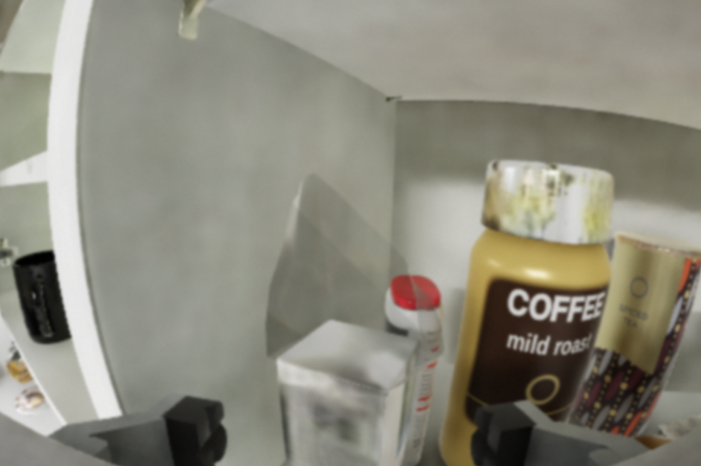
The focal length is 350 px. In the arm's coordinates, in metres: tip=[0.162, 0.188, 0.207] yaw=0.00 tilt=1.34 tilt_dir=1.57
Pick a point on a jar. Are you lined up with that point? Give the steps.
Jar: at (549, 340)
Where the gripper would land if lowered straight down: below the image
Gap right in the image ≈ 0.090 m
Gap up in the image ≈ 0.054 m
Image right, in the arm's axes = (cos(yaw), sin(yaw)) = (cos(0.00), sin(0.00)) = (1.000, 0.000)
Image up, in the arm's axes = (-sin(yaw), cos(yaw)) = (0.000, 1.000)
Move = gap right × image right + gap up × image up = 0.090 × (1.000, 0.000) + 0.054 × (0.000, 1.000) = (0.090, 0.054) m
Target = tip + move = (0.162, 0.188) + (0.090, 0.054) = (0.252, 0.242) m
Distance to move = √(0.090² + 0.054²) = 0.105 m
Lined up (within 0.02 m)? 0.105 ≥ 0.02, so no
